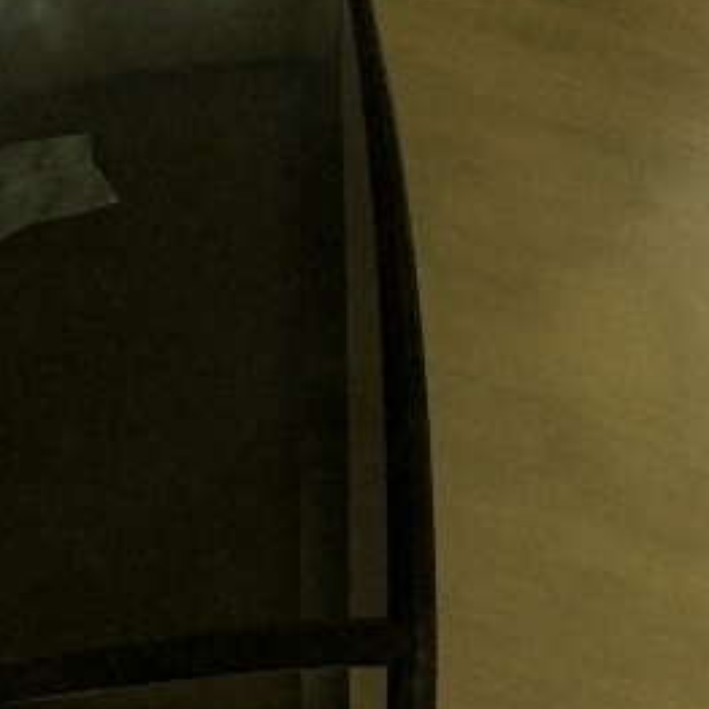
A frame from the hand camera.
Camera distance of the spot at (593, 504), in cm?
about 13.0 centimeters

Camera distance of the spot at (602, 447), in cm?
about 13.5 centimeters

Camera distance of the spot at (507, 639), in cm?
about 11.9 centimeters

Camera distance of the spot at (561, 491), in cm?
about 13.1 centimeters

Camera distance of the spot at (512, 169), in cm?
about 15.9 centimeters

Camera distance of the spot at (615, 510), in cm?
about 13.0 centimeters

